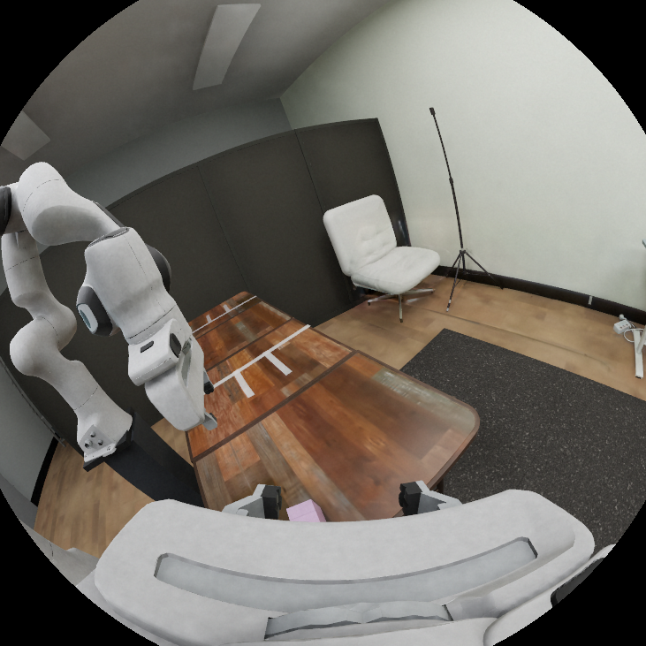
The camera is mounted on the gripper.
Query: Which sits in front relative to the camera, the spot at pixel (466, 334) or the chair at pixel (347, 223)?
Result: The spot at pixel (466, 334)
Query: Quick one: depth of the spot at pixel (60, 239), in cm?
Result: About 25.2 centimeters
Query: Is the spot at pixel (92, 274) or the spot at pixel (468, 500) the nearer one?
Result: The spot at pixel (92, 274)
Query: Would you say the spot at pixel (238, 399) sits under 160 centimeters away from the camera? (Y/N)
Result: Y
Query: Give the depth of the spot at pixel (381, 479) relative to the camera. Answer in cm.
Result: About 40.7 centimeters
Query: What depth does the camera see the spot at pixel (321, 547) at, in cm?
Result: About 7.3 centimeters
